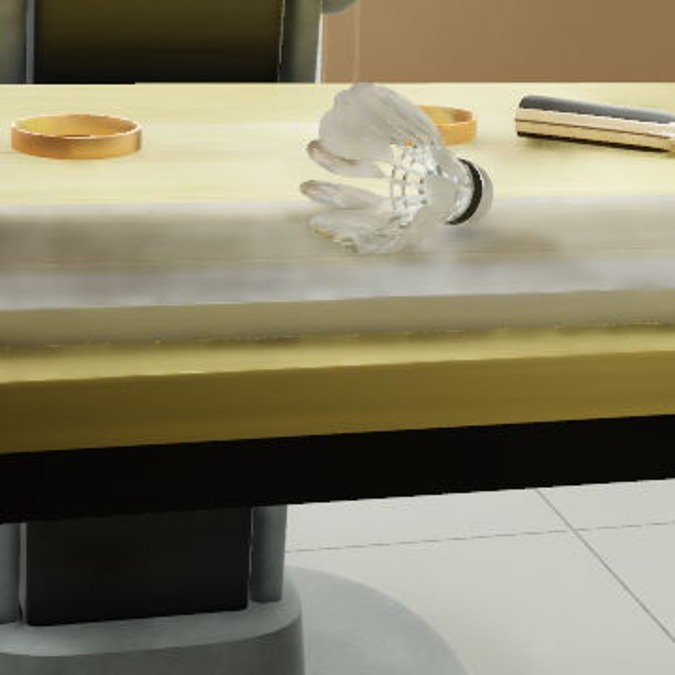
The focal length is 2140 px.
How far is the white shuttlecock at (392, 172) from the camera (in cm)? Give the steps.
Actual size ≈ 6.1 cm
Endpoints: (328, 239), (436, 127)
Apparent size = √((436 - 328)² + (239 - 127)²) = 156 px
Distance from the camera = focal length × actual size / apparent size = 2140 × 6.1 / 156 = 83.7 cm
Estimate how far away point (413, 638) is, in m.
1.686
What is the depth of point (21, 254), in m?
0.796
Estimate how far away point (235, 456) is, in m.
0.768
